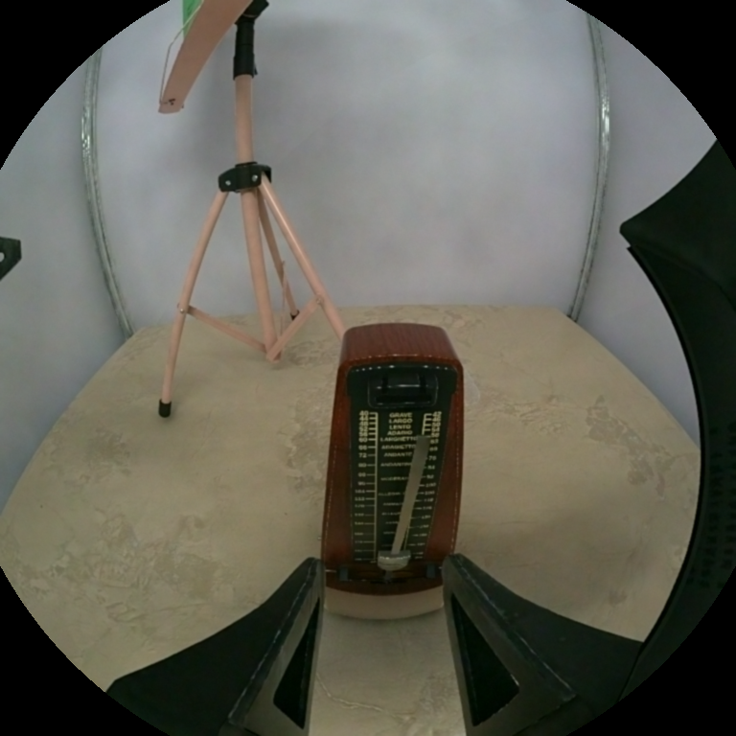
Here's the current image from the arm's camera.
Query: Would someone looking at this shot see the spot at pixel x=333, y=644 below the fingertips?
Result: Yes
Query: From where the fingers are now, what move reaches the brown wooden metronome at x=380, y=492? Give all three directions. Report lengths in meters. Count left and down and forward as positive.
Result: 0.000, -0.016, 0.028
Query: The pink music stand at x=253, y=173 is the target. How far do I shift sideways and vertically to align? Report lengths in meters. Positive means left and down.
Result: 0.126, -0.244
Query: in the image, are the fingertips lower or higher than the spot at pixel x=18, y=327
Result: Lower
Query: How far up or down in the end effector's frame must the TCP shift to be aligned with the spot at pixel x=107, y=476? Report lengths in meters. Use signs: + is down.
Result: 0.090
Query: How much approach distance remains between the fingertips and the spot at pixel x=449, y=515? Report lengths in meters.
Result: 0.036
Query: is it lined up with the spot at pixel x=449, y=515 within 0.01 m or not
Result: No
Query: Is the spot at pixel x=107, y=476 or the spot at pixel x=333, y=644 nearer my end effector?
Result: spot at pixel x=333, y=644
